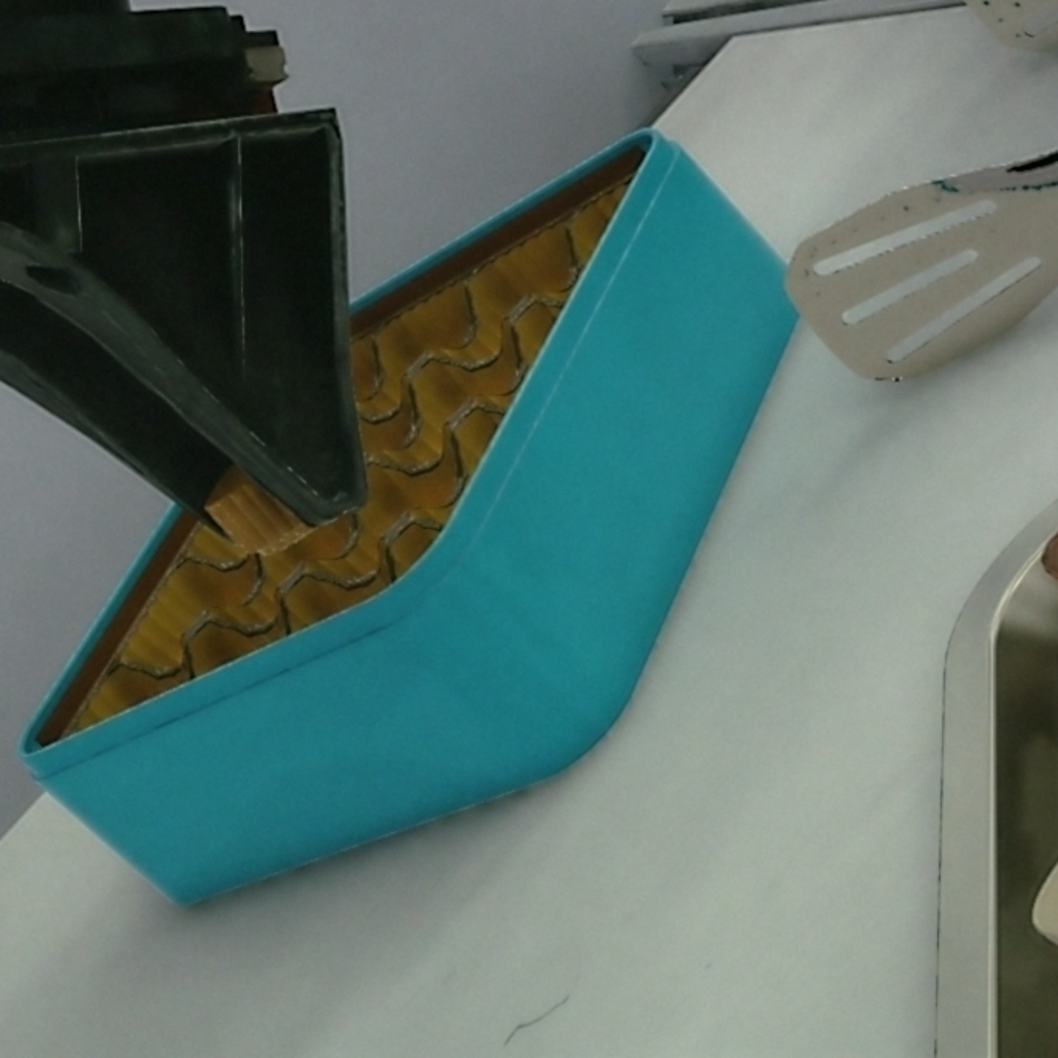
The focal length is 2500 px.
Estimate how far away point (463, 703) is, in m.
0.567
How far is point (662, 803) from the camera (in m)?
0.528
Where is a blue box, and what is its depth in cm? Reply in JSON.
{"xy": [619, 426], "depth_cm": 60.2}
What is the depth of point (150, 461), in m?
0.520
